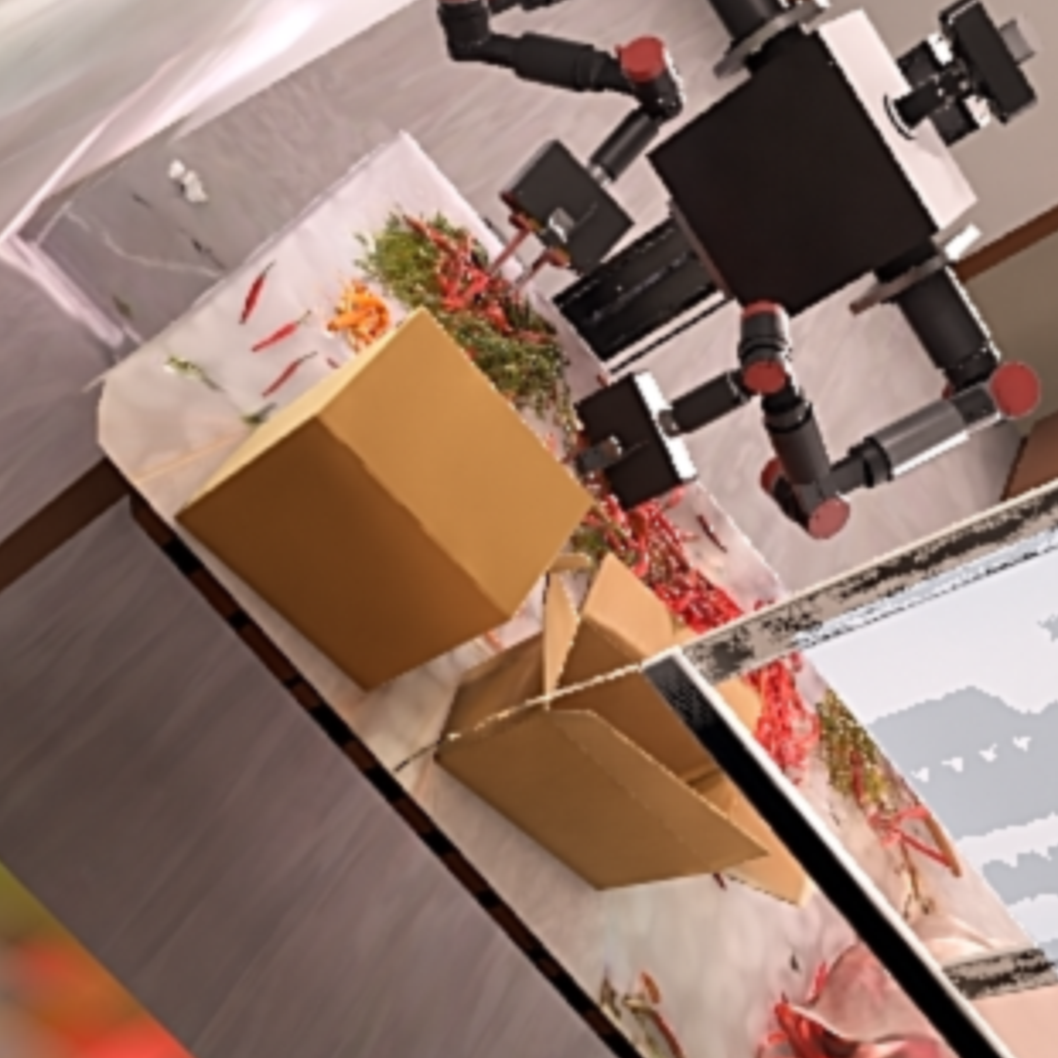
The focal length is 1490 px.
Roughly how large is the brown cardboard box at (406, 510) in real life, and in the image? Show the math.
Real size: about 31.4 cm
Edges: (283, 620), (518, 413)
Size in the image = sqrt((518 - 283)^2 + (620 - 413)^2) = 313 px
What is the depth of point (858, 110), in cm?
183.7
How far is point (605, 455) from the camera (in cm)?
170.2
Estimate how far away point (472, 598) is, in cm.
134.9
